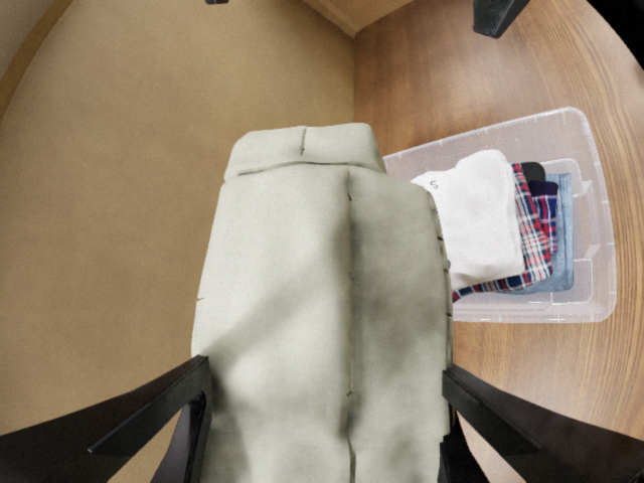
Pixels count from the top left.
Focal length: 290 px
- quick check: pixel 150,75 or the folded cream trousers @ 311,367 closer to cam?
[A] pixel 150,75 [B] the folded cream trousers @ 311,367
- [B] the folded cream trousers @ 311,367
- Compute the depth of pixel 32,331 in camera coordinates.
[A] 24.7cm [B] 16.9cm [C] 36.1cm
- [A] 24.7cm
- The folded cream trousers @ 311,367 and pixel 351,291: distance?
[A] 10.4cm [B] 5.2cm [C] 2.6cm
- [C] 2.6cm
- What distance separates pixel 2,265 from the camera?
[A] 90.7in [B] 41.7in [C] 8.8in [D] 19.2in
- [C] 8.8in
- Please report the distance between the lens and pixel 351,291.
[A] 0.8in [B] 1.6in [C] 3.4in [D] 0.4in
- [C] 3.4in
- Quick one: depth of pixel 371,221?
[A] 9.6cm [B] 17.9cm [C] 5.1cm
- [A] 9.6cm
